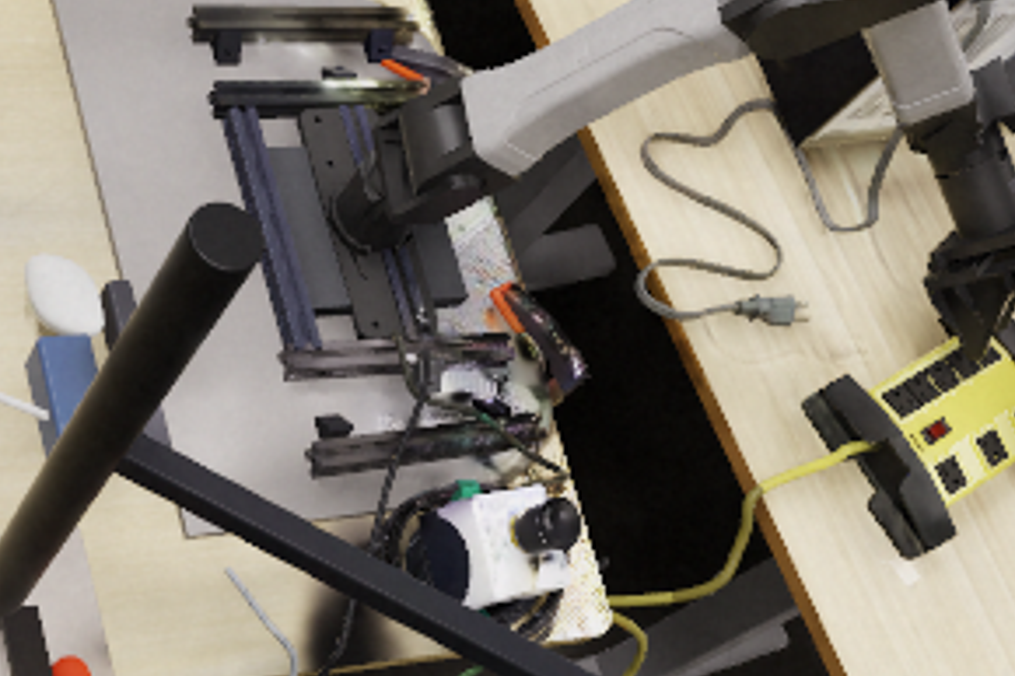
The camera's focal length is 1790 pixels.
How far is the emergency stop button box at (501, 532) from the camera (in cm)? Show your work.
Actual size ≈ 7.6 cm
Edges: (493, 493), (516, 598)
Apparent size = √((516 - 493)² + (598 - 493)²) = 107 px
Distance = focal length · actual size / apparent size = 1790 · 7.6 / 107 = 127.1 cm
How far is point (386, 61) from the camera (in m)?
1.485
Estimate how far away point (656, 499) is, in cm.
250.5
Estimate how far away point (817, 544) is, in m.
1.467
